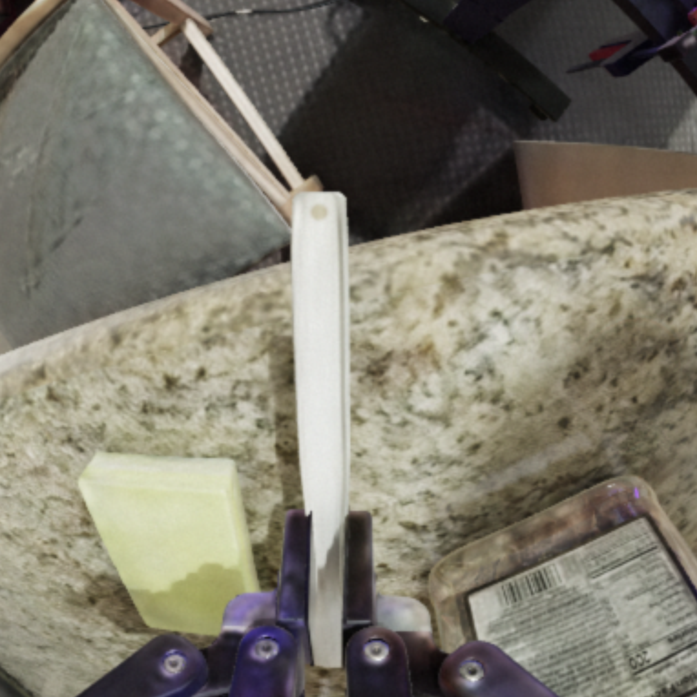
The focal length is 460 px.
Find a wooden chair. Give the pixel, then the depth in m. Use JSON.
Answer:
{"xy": [28, 166], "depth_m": 0.411}

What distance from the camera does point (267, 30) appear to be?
88.7 cm

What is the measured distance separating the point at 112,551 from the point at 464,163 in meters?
1.076

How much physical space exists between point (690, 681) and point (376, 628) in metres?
0.123

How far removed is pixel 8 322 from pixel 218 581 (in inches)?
21.13

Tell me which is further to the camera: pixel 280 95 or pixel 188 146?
pixel 280 95

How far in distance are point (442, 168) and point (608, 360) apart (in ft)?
3.199

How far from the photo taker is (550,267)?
0.154 m

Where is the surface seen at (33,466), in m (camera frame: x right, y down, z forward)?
(-0.159, 0.058, 0.191)

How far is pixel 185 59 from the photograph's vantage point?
0.906 meters

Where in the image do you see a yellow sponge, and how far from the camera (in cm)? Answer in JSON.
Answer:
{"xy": [159, 535], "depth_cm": 17.7}

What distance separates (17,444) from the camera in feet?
0.607

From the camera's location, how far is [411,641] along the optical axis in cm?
8.2

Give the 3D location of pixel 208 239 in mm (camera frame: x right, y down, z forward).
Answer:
(-151, -118, 477)

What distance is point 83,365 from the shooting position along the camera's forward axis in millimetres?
168

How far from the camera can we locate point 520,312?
0.529 feet

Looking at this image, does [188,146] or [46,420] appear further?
[188,146]

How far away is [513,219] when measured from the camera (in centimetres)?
15.8
